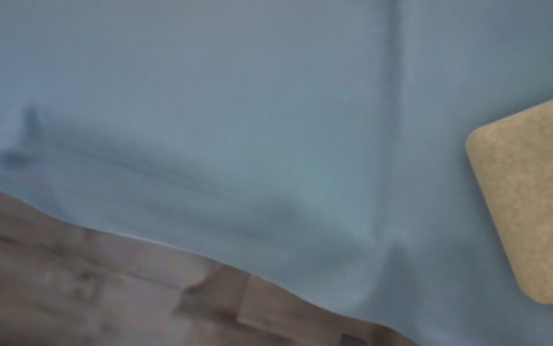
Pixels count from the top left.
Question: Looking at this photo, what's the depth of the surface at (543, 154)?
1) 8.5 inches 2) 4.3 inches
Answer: 1)

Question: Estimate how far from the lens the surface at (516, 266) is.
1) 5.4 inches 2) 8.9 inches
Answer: 2)

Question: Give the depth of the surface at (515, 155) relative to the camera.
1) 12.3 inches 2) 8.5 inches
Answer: 2)

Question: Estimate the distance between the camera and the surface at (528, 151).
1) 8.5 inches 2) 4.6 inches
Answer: 1)

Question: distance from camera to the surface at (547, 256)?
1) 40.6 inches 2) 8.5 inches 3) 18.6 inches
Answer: 2)

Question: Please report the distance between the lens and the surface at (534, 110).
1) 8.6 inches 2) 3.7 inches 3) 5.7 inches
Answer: 1)

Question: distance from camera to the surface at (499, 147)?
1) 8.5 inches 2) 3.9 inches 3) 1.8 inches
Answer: 1)

